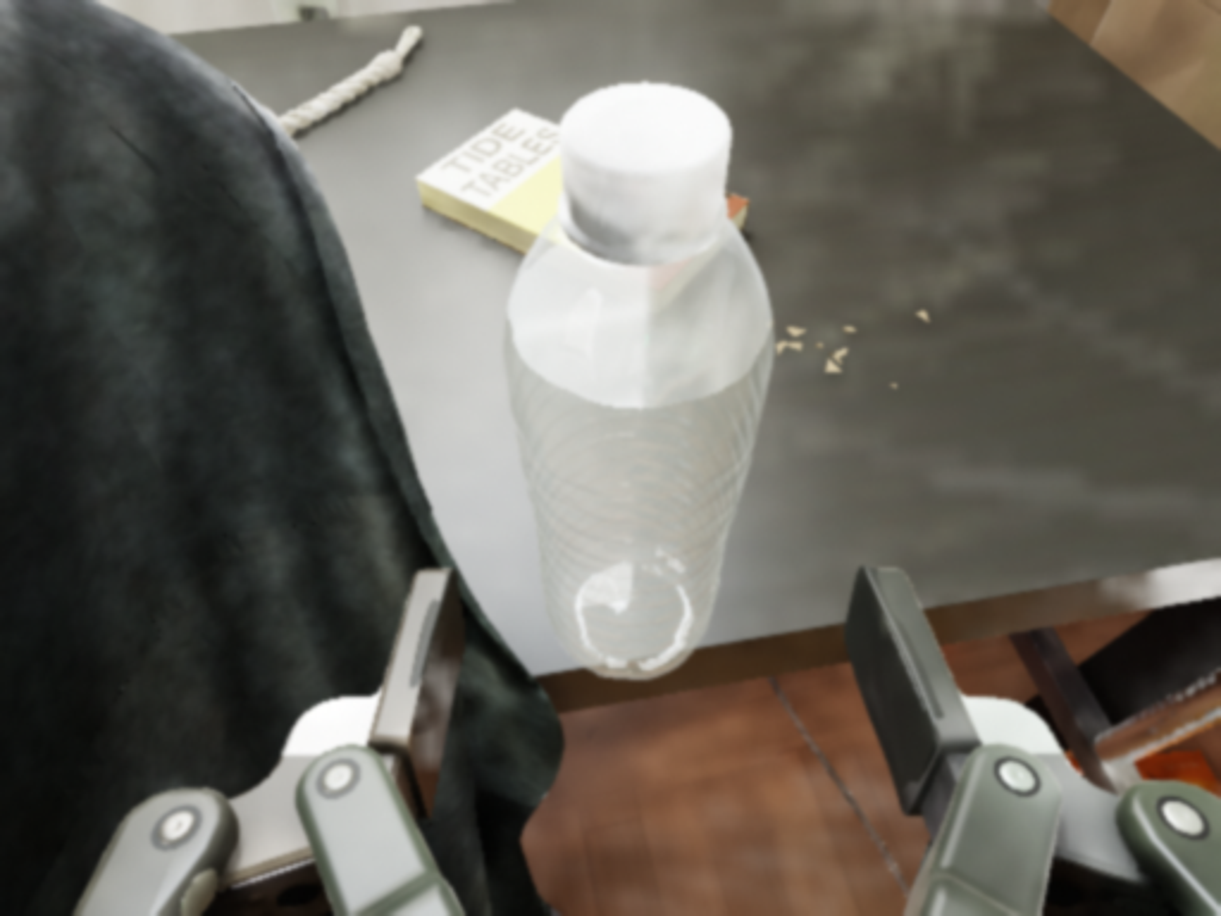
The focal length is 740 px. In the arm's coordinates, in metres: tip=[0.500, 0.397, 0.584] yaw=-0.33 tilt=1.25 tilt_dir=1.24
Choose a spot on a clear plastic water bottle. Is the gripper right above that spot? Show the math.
Clear plastic water bottle: at (688, 375)
Spot straight below the gripper: (625, 890)
Gap right in the image ≈ 0.005 m
Gap up in the image ≈ 0.025 m
Image right, in the arm's axes = (cos(yaw), sin(yaw)) = (cos(-0.33), sin(-0.33)) = (0.946, -0.324)
Image up, in the arm's axes = (-sin(yaw), cos(yaw)) = (0.324, 0.946)
Move = gap right * image right + gap up * image up = 0.005 * (0.946, -0.324) + 0.025 * (0.324, 0.946) = (0.013, 0.022) m
Target = tip + move = (0.500, 0.397) + (0.013, 0.022) = (0.513, 0.419) m
Distance to move = sqrt(0.013^2 + 0.022^2) = 0.026 m
Lined up (within 0.02 m)? 0.026 >= 0.02, so no
